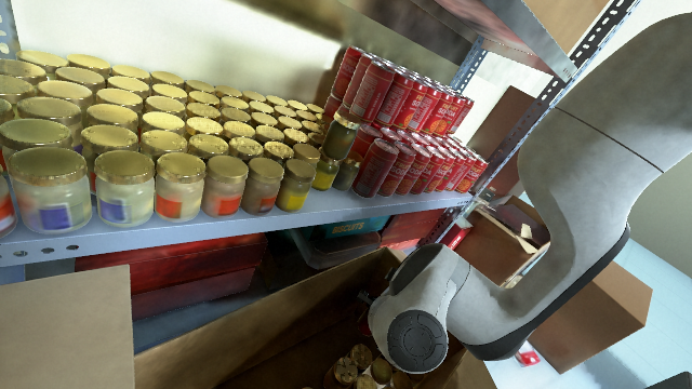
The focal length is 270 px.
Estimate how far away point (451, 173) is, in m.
0.733
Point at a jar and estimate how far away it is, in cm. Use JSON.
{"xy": [60, 208], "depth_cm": 26.2}
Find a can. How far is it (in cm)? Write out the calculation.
Position in the image: (370, 92)
Edge pixels: (360, 87), (383, 98)
Size in pixels = sqrt((383 - 360)**2 + (98 - 87)**2) = 25 px
True size ~ 5.4 cm
Depth = focal length * true size / size in pixels = 270 * 5.4 / 25 = 58.3 cm
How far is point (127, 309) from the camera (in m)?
0.270
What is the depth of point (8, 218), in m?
0.253
